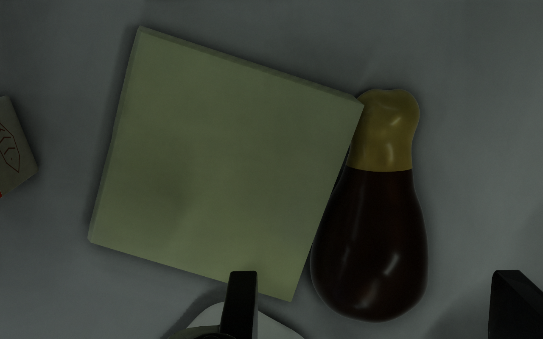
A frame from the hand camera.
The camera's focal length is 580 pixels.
the brown toy drumstick at pixel [368, 271] camera distance - 0.20 metres.
estimated depth of the spot at [358, 317] - 0.21 metres.
camera depth of the spot at [132, 10] - 0.20 metres.
